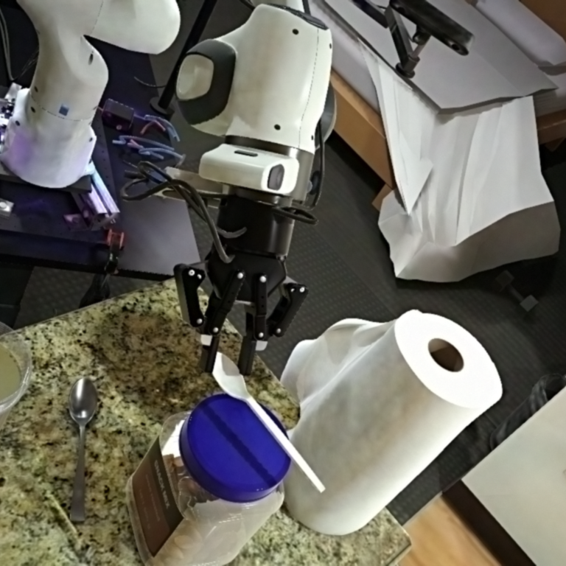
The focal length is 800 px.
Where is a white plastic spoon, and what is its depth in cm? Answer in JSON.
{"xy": [232, 381], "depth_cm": 80.5}
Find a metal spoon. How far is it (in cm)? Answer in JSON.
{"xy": [86, 399], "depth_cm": 94.5}
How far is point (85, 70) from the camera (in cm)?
127.7
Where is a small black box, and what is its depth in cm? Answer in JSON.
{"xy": [111, 112], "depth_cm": 169.0}
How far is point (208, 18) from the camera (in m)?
1.69
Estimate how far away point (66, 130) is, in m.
1.34
